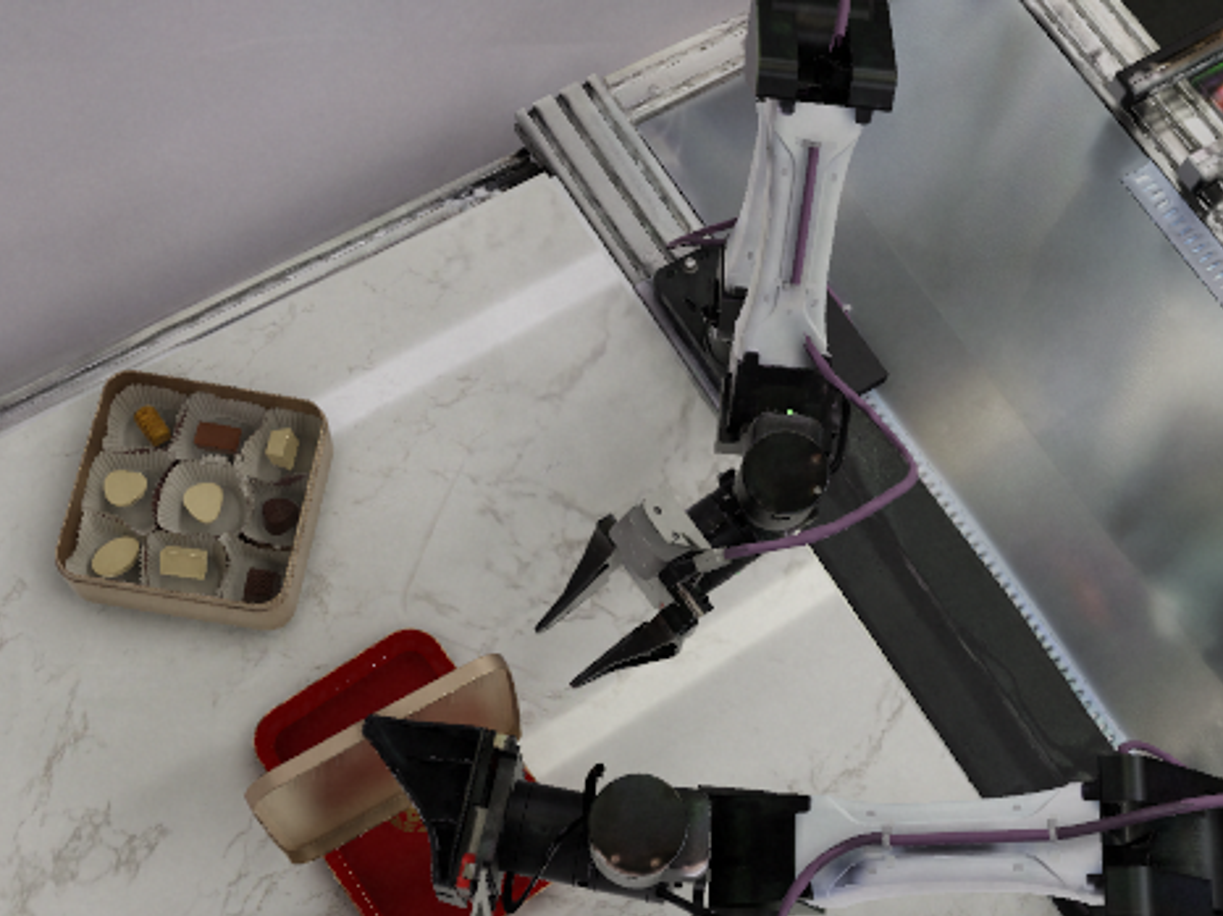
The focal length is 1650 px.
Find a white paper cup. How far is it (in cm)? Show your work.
Location: (166, 397)
Endpoints: (107, 415), (177, 429)
Apparent size = √((177 - 107)² + (429 - 415)²) = 71 px
Real size ≈ 5.7 cm
Depth = focal length × real size / apparent size = 1650 × 5.7 / 71 = 132.5 cm
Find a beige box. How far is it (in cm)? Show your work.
Location: (140, 597)
Endpoints: (76, 479), (317, 521)
Apparent size = √((317 - 76)² + (521 - 479)²) = 245 px
Real size ≈ 19.7 cm
Depth = focal length × real size / apparent size = 1650 × 19.7 / 245 = 132.7 cm
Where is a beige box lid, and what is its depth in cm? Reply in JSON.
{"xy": [326, 788], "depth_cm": 111.6}
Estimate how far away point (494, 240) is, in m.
1.497
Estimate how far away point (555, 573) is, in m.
1.390
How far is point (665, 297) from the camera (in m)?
1.468
